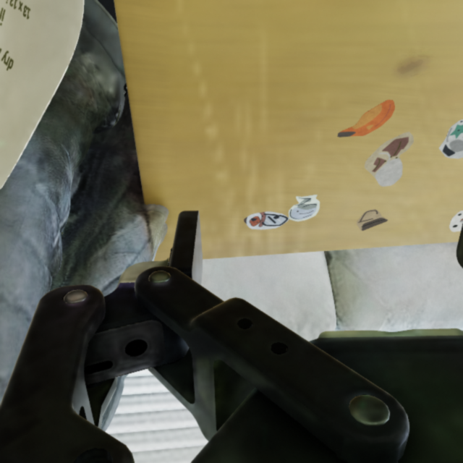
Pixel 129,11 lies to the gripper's left.
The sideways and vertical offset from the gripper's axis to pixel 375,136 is 12.5 cm right and 7.9 cm down.
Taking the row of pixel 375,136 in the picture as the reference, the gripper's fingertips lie below it.
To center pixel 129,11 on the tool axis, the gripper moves 10.7 cm left and 5.0 cm up.
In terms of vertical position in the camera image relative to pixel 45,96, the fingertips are further down.
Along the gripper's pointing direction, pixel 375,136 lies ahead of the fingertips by 34.9 cm.
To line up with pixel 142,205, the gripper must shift left.
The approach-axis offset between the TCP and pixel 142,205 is 36.6 cm.
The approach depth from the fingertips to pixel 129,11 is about 24.6 cm.
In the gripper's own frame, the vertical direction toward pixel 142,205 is down.
